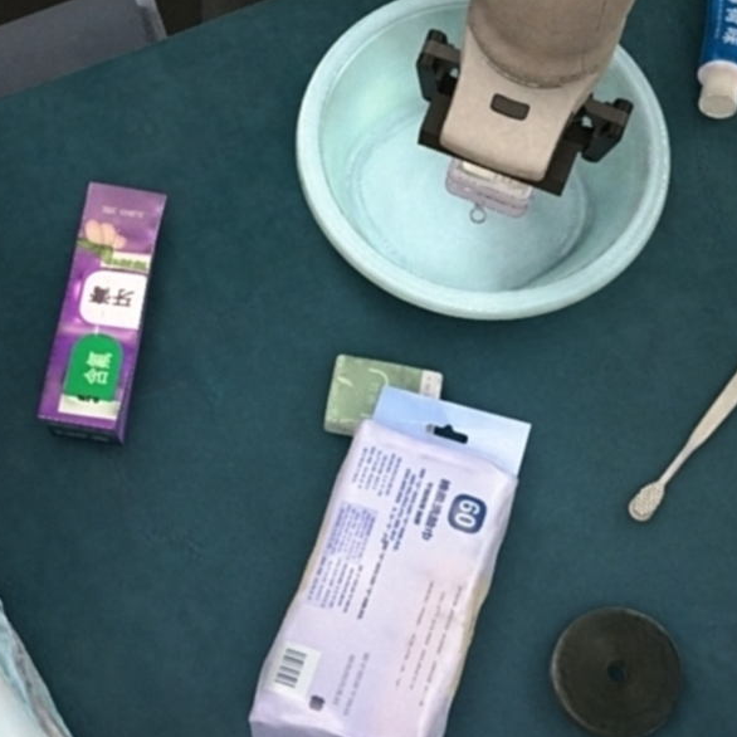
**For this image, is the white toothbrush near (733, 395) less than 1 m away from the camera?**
nope

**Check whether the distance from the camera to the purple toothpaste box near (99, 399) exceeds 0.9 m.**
yep

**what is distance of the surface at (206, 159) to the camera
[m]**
approximately 1.42 m

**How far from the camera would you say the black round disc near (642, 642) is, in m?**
approximately 1.28 m

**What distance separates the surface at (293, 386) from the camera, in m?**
approximately 1.35 m

